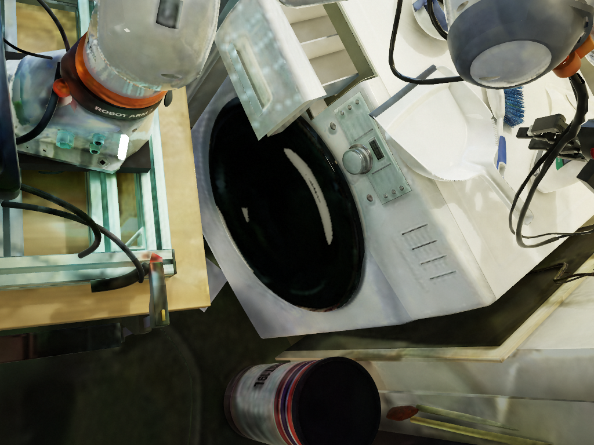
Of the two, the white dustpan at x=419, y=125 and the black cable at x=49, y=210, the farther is the white dustpan.
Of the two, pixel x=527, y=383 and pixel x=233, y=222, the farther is pixel x=233, y=222.
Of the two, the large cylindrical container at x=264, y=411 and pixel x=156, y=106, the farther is the large cylindrical container at x=264, y=411.
